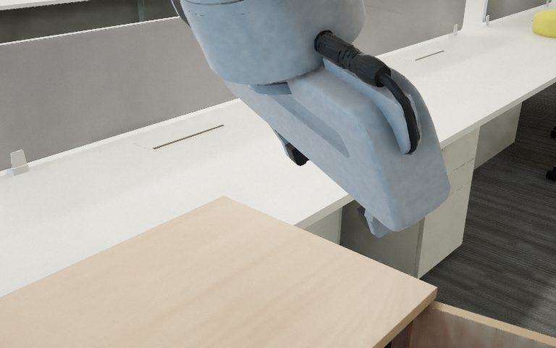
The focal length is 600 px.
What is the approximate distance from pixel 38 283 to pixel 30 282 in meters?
0.29

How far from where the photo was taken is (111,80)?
1.63 m

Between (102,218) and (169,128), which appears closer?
(102,218)

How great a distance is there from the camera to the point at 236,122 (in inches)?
73.97

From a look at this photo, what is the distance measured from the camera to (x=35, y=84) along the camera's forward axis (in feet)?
4.82

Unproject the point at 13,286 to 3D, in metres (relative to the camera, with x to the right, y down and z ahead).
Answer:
(-0.466, 0.197, 1.065)

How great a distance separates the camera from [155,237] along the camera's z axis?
936 millimetres

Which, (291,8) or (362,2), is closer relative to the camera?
(291,8)

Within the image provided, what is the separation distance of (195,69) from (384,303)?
4.046ft

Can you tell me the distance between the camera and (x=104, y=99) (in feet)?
5.35

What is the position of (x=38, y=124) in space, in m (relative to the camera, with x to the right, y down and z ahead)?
(-0.595, -0.123, 1.501)

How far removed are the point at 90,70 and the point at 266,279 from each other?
0.97 metres

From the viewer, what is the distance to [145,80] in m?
1.72

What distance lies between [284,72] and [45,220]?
1.12m

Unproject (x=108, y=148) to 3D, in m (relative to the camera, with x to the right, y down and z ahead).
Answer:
(-0.463, -0.068, 1.658)

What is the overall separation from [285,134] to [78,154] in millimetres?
1358

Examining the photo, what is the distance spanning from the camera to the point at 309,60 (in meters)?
0.29

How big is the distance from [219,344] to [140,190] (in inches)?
30.47

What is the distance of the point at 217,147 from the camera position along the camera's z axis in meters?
1.69

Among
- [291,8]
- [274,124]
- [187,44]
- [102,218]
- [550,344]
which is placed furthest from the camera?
[187,44]

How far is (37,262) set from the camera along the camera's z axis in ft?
3.73

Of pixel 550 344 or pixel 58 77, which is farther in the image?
pixel 58 77

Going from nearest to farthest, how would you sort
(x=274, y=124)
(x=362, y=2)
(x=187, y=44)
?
(x=362, y=2)
(x=274, y=124)
(x=187, y=44)
